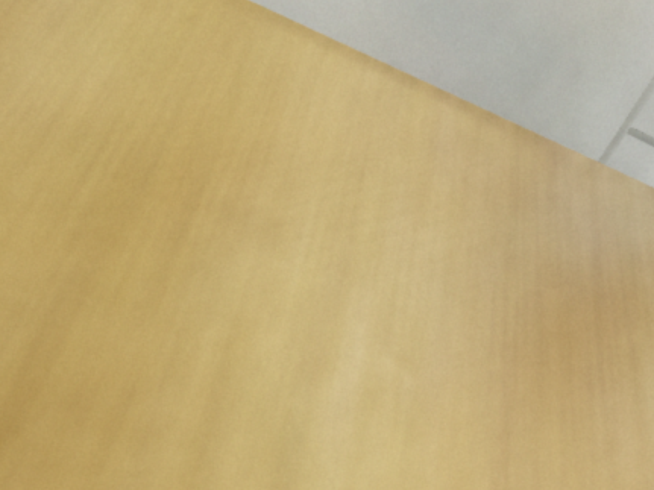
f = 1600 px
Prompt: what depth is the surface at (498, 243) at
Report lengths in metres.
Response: 0.696 metres.

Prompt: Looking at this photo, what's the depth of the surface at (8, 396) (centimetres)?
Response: 46.2 centimetres.

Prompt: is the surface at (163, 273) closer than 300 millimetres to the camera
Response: Nope.

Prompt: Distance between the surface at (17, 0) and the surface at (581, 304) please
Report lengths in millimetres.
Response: 273 millimetres.

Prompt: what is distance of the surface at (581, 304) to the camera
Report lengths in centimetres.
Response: 68.1 centimetres.

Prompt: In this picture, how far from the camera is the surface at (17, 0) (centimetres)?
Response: 69.2 centimetres.

